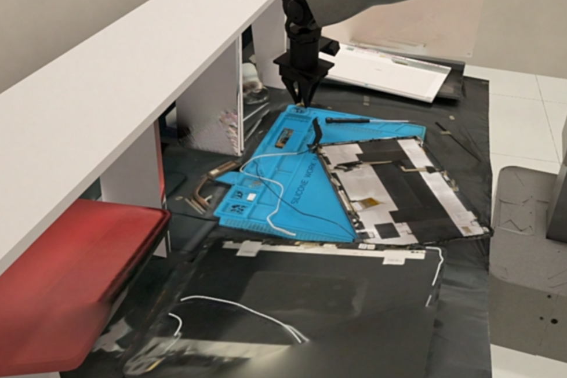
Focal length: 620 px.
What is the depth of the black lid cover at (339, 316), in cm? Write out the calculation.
True size ~ 34.3 cm
Endpoints: (166, 302), (433, 325)
Size in the image = sqrt((433 - 166)**2 + (325 - 302)**2) = 268 px
Depth = focal length * true size / size in the image = 620 * 34.3 / 268 = 79.4 cm
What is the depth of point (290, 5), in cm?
111.5
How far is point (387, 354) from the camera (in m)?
0.701
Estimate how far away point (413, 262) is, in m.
0.829
